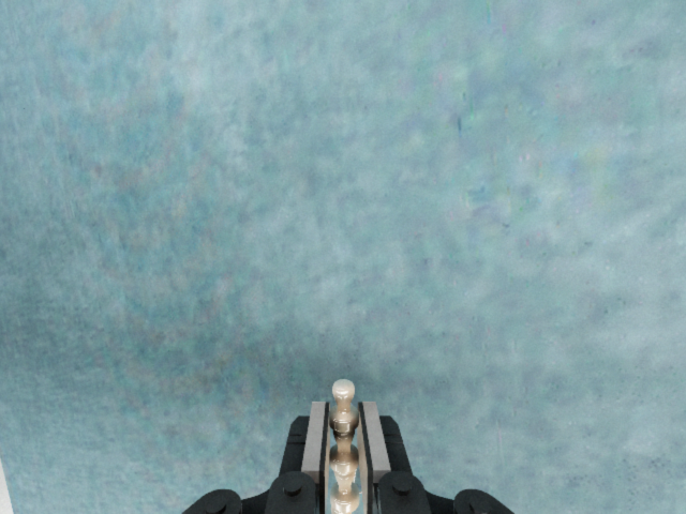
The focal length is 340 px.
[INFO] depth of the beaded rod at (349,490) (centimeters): 13.1
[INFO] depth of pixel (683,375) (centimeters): 15.1
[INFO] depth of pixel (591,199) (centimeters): 14.9
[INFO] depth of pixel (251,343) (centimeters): 19.4
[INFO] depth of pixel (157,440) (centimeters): 21.8
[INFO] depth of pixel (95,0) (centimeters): 18.4
